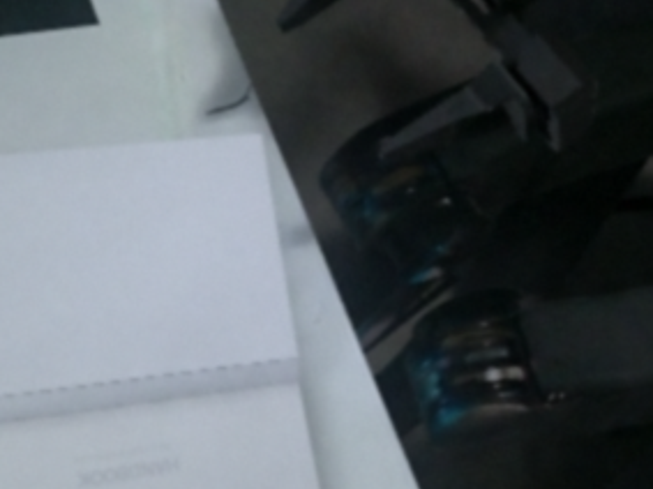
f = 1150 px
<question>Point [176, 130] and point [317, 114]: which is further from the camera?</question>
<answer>Point [317, 114]</answer>
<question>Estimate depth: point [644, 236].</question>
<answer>About 1.607 m</answer>
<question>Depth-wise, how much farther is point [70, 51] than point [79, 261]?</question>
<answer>About 0.106 m</answer>
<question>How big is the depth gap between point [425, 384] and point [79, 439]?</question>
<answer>About 0.305 m</answer>
